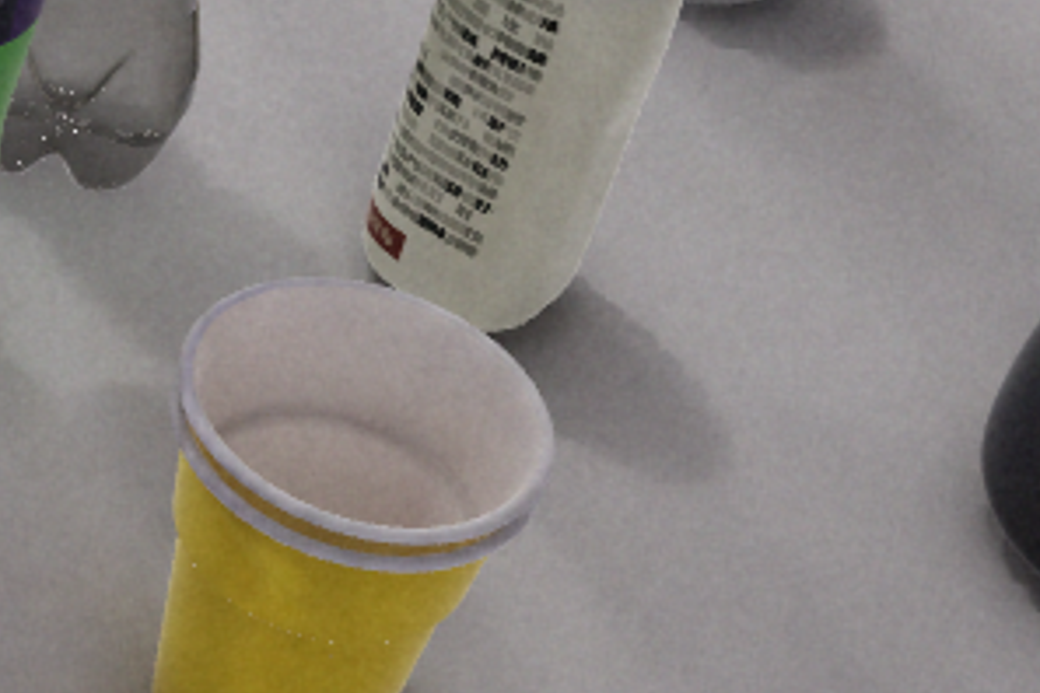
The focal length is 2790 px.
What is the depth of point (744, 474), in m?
0.686
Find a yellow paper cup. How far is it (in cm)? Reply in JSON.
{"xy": [278, 677], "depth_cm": 54.5}
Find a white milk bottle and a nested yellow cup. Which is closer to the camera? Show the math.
White milk bottle: at (548, 15), depth: about 63.5 cm
Nested yellow cup: at (439, 470), depth: about 56.8 cm
Comparison: 56.8 < 63.5
Closer: nested yellow cup
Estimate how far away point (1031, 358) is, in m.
0.672
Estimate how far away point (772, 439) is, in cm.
69.8
